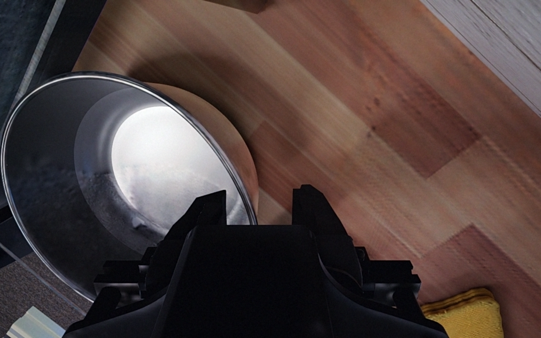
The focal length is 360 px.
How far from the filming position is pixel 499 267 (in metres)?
0.17

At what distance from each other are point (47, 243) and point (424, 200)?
0.18m

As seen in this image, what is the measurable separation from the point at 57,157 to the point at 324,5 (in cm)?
14.3

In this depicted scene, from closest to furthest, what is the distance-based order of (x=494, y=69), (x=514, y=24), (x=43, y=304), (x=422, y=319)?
(x=514, y=24)
(x=422, y=319)
(x=494, y=69)
(x=43, y=304)

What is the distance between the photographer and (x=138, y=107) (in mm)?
180

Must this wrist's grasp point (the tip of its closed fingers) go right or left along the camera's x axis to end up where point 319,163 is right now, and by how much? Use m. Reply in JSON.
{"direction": "right", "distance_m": 0.028}

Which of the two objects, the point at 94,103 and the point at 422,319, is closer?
the point at 422,319

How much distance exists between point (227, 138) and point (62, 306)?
1270 millimetres

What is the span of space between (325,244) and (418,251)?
0.09 m

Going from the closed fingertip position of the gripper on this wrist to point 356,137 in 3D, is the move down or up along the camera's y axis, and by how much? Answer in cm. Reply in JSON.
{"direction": "up", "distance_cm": 3.3}

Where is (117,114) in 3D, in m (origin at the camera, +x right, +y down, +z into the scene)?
(-0.078, -0.028, 0.183)

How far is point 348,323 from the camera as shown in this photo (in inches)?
3.48

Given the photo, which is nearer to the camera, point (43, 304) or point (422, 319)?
point (422, 319)

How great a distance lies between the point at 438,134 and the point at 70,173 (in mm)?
179

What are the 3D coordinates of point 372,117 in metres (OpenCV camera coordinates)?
(0.044, -0.023, 0.156)

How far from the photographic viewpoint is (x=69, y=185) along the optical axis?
18.6 centimetres

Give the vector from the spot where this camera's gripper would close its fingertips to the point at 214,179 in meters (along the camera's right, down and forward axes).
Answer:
(-0.025, -0.013, 0.036)

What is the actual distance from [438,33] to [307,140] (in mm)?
68

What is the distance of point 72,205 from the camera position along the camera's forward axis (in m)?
0.19

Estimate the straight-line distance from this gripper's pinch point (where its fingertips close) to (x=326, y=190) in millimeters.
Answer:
41

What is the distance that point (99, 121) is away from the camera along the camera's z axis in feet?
0.60

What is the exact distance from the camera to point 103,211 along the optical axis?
0.661ft

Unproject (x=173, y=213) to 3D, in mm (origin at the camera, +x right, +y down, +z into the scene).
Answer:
(-55, 26, 203)

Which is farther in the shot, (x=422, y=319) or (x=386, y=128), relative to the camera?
(x=386, y=128)

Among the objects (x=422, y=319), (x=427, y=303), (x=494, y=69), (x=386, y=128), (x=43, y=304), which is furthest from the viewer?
(x=43, y=304)

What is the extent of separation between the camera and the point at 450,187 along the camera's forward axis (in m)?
0.16

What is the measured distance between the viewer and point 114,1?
6.37 inches
